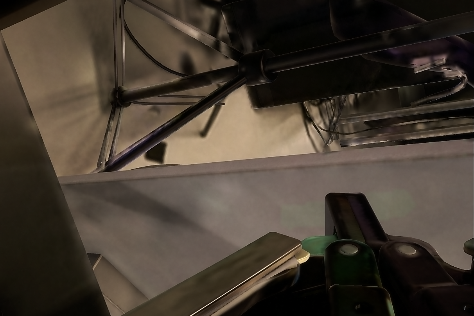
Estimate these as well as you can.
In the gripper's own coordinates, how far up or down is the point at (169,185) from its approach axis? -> Down: 3.5cm
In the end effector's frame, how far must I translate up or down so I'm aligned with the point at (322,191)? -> Down: 1.8cm
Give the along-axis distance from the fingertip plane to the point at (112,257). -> About 20.7cm
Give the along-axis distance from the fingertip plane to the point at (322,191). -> About 6.7cm
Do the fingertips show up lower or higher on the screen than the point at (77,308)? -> Higher
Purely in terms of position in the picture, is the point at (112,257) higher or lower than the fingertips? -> Lower
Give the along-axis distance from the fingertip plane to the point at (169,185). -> About 11.4cm
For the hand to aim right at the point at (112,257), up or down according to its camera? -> Down
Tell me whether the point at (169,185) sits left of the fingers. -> Yes
